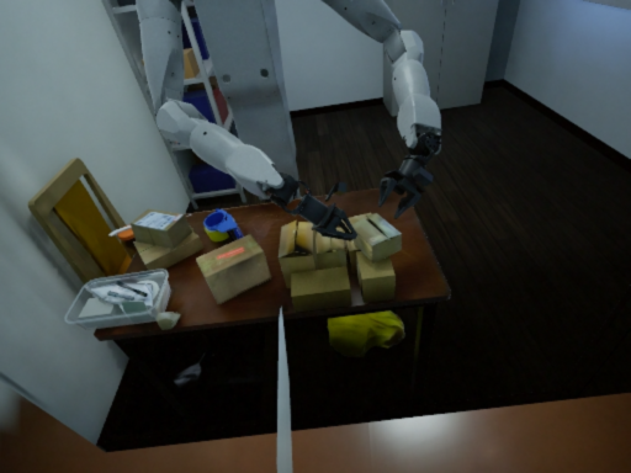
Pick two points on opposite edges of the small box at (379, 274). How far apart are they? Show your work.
True span ~ 9.0 cm
Edges: (358, 277), (394, 273)
Span in the image = sqrt((394 - 358)**2 + (277 - 273)**2) = 36 px
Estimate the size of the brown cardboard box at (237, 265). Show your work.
True span ~ 17.2 cm
Edges: (207, 281), (264, 253)
Span in the image = sqrt((264 - 207)**2 + (281 - 253)**2) = 64 px
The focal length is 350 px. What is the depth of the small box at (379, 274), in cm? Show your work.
Distance from the camera = focal length * true span / span in the image = 350 * 9.0 / 36 = 87.5 cm
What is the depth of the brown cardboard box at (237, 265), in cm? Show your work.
Distance from the camera = focal length * true span / span in the image = 350 * 17.2 / 64 = 94.1 cm
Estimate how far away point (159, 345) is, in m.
1.841
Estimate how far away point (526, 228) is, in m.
2.149
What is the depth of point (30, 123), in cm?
130.7
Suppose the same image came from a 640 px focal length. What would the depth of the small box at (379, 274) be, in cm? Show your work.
Distance from the camera = focal length * true span / span in the image = 640 * 9.0 / 36 = 160.0 cm
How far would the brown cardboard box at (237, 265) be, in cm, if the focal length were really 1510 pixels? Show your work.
Distance from the camera = focal length * true span / span in the image = 1510 * 17.2 / 64 = 405.8 cm
